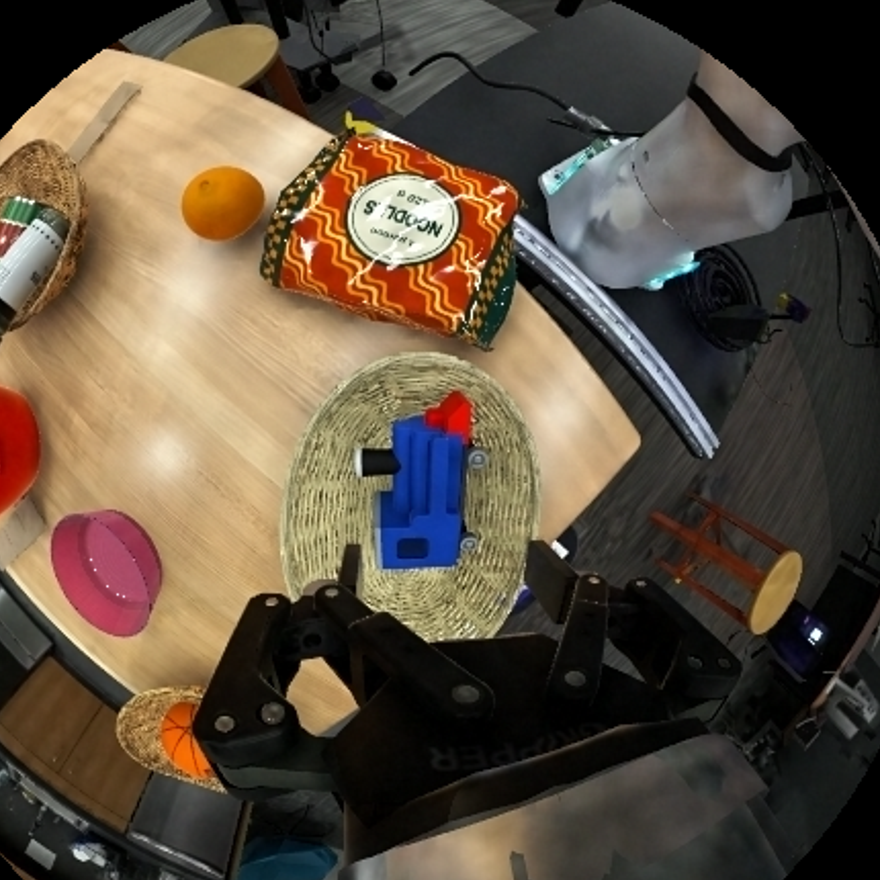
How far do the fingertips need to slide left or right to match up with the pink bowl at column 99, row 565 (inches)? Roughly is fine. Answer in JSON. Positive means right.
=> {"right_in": -12}
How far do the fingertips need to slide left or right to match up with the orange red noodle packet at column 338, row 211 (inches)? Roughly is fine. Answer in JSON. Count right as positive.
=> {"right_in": -2}
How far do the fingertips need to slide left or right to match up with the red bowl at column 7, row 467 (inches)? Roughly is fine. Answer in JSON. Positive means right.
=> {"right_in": -14}
